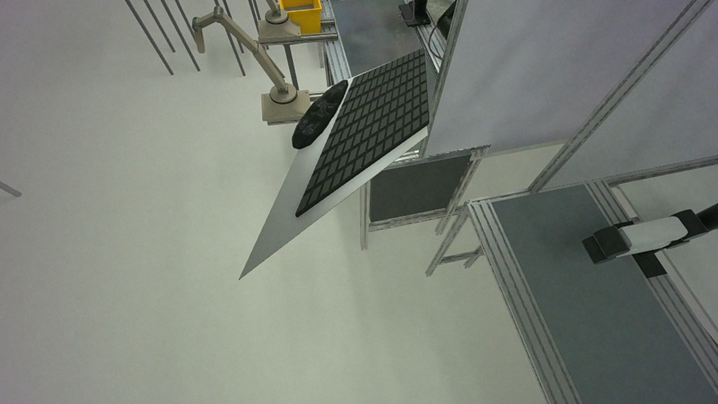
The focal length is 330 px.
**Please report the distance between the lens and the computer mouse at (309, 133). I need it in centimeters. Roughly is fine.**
96 centimetres

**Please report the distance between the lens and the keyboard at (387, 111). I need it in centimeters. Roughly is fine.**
102 centimetres

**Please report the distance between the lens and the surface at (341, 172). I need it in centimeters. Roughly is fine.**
91 centimetres

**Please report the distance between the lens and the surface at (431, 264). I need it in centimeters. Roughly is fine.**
191 centimetres

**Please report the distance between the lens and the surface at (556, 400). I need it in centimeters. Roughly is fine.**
94 centimetres

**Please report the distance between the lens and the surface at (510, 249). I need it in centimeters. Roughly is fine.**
116 centimetres

